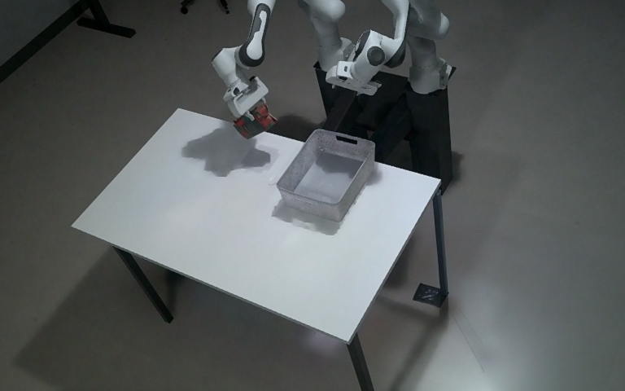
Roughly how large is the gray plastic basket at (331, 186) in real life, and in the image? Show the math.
Actual size ≈ 36.8 cm
Edges: (303, 211), (350, 135)
Apparent size = √((350 − 303)² + (211 − 135)²) = 89 px
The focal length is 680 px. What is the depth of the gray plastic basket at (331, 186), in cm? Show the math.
Depth = focal length × actual size ÷ apparent size = 680 × 36.8 ÷ 89 = 281.2 cm
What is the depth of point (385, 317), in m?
3.16
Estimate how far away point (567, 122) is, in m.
3.73
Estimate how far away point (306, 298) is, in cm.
240.7
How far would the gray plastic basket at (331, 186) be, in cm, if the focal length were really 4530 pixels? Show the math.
Depth = focal length × actual size ÷ apparent size = 4530 × 36.8 ÷ 89 = 1873.1 cm
